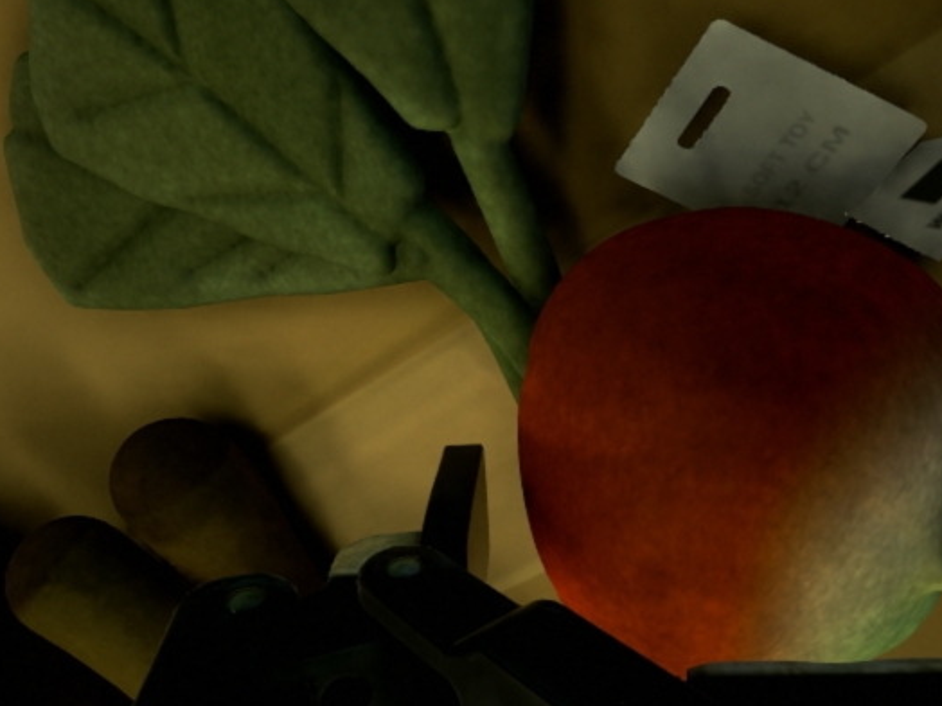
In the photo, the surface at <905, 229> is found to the right of the gripper.
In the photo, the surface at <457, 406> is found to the left of the gripper.
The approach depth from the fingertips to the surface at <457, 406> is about 3.1 centimetres.
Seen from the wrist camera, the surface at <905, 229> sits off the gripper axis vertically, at 4.1 centimetres up.
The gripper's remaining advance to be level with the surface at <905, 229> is 1.0 centimetres.
